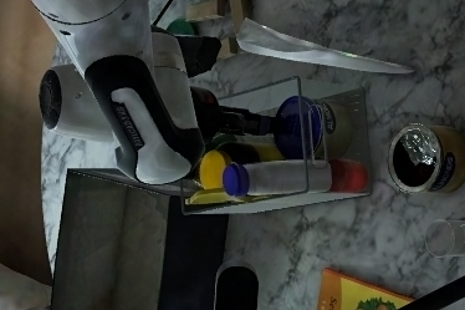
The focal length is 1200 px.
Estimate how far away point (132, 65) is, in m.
1.156
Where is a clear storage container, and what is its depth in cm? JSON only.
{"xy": [325, 186], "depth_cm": 152.2}
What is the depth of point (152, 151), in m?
1.289
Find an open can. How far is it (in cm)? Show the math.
Position in the image: (449, 161)
Edge pixels: (427, 192), (430, 125)
Span in the image = √((430 - 427)² + (192 - 125)²) = 67 px
Real span ≈ 8.2 cm
Distance from the camera = focal length · real span / span in the image = 1200 · 8.2 / 67 = 146.9 cm
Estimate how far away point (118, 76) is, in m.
1.158
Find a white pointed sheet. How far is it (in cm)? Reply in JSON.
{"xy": [274, 44], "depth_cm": 138.8}
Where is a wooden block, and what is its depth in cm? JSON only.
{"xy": [192, 13], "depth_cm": 184.6}
